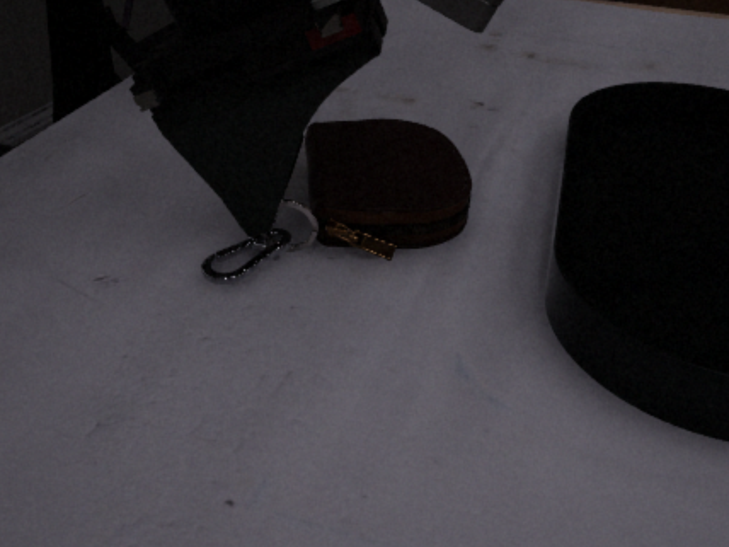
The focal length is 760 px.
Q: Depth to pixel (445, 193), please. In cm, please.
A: ~38.9 cm
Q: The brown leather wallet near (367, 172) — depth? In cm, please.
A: ~40.3 cm
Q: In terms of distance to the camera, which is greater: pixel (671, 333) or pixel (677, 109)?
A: pixel (677, 109)
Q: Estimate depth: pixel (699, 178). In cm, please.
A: ~45.4 cm
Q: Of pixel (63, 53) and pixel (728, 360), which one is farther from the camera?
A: pixel (63, 53)
